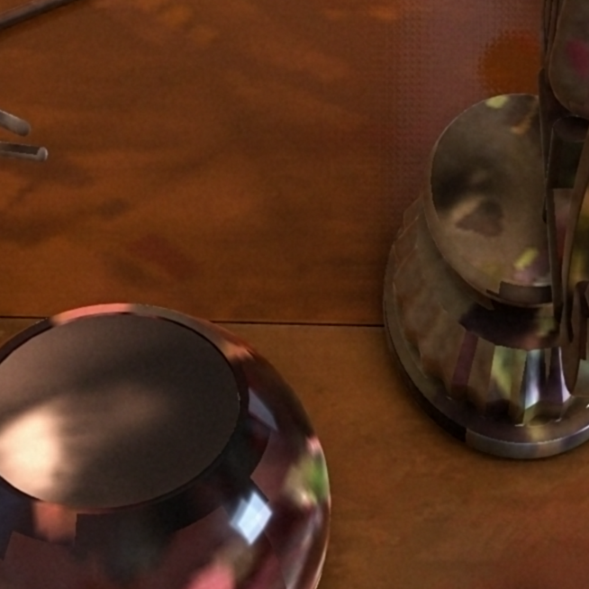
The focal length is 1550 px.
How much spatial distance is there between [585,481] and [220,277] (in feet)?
0.319

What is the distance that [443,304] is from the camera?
317 mm

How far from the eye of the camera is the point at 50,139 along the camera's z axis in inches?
15.52

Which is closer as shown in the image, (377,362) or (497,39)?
(377,362)

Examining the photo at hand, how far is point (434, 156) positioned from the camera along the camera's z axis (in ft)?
1.074

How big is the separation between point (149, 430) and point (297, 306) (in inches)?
4.04

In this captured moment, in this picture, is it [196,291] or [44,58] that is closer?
[196,291]

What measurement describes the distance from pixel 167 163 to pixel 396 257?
0.075m

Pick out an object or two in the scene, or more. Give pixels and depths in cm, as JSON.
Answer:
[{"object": "dark metal ornament", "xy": [532, 337], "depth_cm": 30.8}, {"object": "dark burgundy round container", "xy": [149, 442], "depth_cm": 25.0}]

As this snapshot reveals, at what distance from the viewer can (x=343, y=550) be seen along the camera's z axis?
0.301 metres

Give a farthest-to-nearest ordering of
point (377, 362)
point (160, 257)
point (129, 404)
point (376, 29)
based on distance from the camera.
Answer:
point (376, 29), point (160, 257), point (377, 362), point (129, 404)

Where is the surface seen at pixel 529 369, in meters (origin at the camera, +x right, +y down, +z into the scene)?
(0.047, 0.015, 0.308)

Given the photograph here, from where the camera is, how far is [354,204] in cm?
37.4

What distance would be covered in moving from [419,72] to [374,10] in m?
0.031

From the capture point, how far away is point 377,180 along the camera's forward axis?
380mm

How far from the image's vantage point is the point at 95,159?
15.27 inches

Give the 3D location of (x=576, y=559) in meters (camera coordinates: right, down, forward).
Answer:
(0.055, 0.051, 0.299)

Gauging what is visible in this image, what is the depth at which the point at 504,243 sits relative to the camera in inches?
12.09
